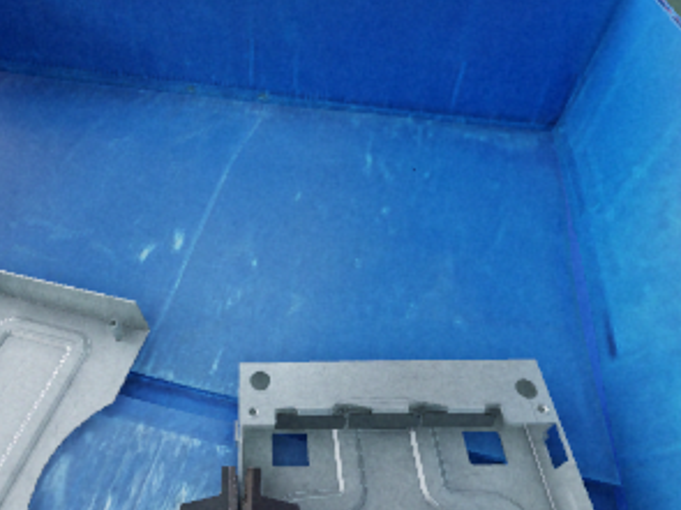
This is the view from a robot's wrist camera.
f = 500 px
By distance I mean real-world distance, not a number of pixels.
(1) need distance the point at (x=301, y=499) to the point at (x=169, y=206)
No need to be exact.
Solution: 17 cm
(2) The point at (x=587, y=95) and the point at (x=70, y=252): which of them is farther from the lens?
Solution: the point at (x=587, y=95)
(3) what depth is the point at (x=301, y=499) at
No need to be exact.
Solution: 18 cm
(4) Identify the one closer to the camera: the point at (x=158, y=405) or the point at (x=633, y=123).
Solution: the point at (x=158, y=405)
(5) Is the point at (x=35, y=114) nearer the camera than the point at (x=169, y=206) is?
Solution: no
